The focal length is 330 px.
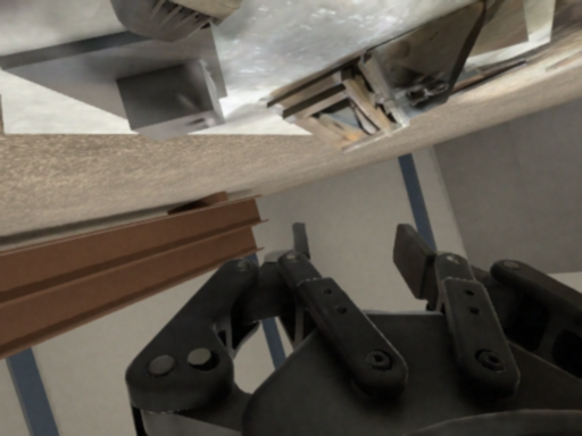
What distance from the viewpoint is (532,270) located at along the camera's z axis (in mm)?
117

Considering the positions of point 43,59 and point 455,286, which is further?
point 43,59

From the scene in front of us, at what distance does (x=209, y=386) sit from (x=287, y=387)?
17 mm

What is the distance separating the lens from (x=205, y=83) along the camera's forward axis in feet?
1.403

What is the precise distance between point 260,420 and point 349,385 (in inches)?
0.81

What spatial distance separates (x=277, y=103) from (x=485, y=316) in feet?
2.136

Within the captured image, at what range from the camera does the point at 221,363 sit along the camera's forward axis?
0.076 metres

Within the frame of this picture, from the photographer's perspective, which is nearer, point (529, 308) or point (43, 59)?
point (529, 308)

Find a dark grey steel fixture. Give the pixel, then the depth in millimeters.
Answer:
(173,91), 424 millimeters

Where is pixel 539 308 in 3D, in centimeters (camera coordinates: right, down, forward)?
(8.6, 3.1, 11.5)

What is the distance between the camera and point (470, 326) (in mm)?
83

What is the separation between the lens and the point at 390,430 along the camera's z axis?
0.210ft

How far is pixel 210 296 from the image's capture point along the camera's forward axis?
0.101 metres

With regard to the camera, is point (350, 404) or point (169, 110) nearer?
point (350, 404)

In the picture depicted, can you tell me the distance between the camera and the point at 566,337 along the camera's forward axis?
104mm

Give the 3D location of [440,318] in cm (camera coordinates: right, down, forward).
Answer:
(4.3, 2.9, 9.6)

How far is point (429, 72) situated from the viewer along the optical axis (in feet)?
2.117

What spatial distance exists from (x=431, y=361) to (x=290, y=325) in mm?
54
